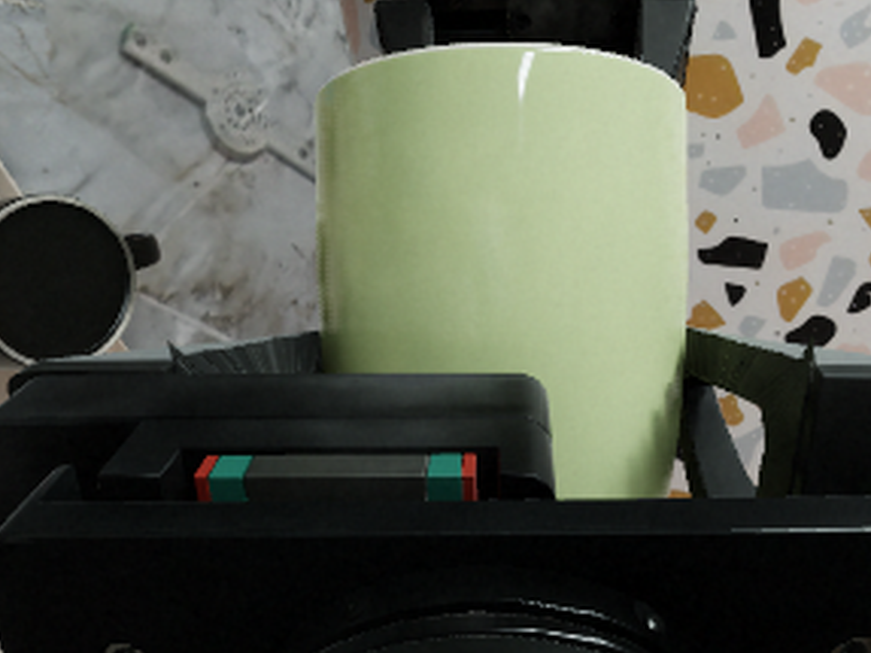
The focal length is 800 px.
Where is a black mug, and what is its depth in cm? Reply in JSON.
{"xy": [74, 265], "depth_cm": 37.0}
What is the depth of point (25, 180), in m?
0.449
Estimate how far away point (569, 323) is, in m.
0.139
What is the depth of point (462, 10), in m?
0.323
